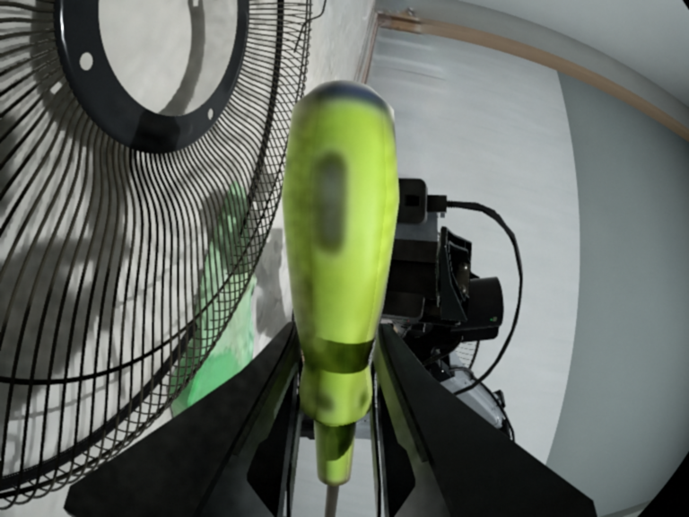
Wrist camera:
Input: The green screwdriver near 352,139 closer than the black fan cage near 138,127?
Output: yes
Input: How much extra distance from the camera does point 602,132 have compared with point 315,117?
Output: Roughly 91.7 cm.
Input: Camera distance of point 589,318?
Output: 85.3 cm from the camera.
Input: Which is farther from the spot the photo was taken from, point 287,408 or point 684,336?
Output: That would be point 684,336.
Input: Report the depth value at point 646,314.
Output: About 83.0 cm.
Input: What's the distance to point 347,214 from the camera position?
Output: It's roughly 7.1 cm from the lens.
